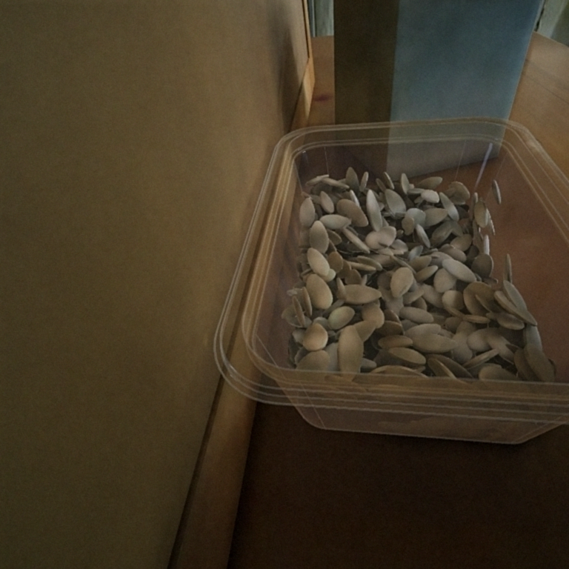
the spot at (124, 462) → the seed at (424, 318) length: 5.3 inches.
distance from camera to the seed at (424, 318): 6.8 inches.
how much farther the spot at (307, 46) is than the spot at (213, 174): 14.3 inches.
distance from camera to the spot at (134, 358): 3.4 inches.
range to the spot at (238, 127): 6.8 inches.
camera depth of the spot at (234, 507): 5.4 inches.
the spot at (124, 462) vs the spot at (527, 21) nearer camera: The spot at (124, 462).
